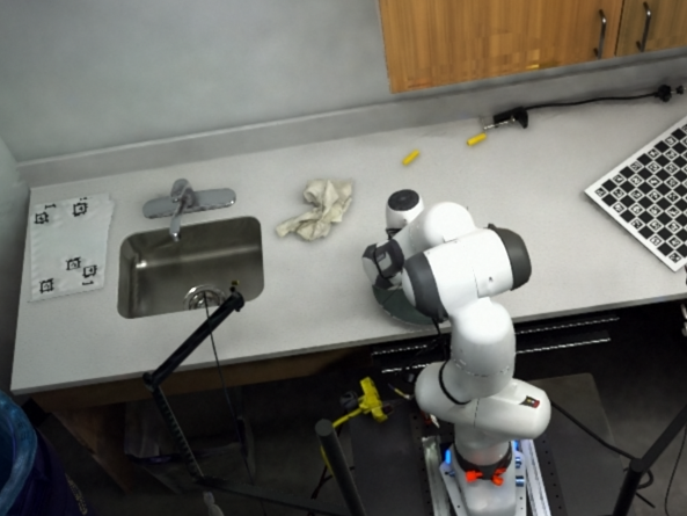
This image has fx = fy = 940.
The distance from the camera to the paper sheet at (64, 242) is 2.47 meters.
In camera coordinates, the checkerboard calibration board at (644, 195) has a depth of 2.30 meters.
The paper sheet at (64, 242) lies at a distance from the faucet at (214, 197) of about 0.42 meters.
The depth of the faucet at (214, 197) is 2.47 meters.
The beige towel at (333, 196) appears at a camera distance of 2.37 meters.
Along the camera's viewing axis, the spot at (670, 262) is 2.21 meters out.
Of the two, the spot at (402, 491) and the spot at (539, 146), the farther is the spot at (539, 146).
